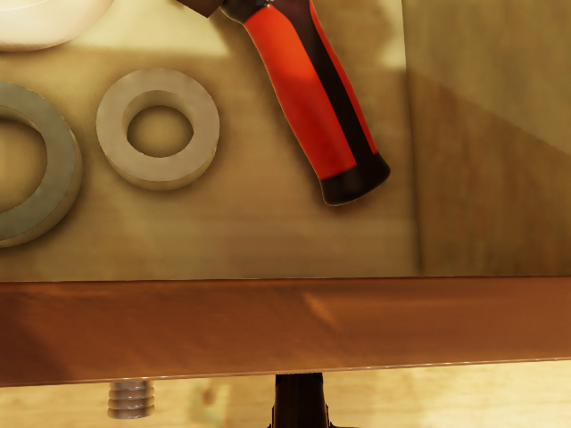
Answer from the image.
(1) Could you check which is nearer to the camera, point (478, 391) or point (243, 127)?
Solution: point (243, 127)
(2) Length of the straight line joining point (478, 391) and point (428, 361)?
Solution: 112.9 centimetres
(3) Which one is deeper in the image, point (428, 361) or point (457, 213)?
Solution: point (457, 213)
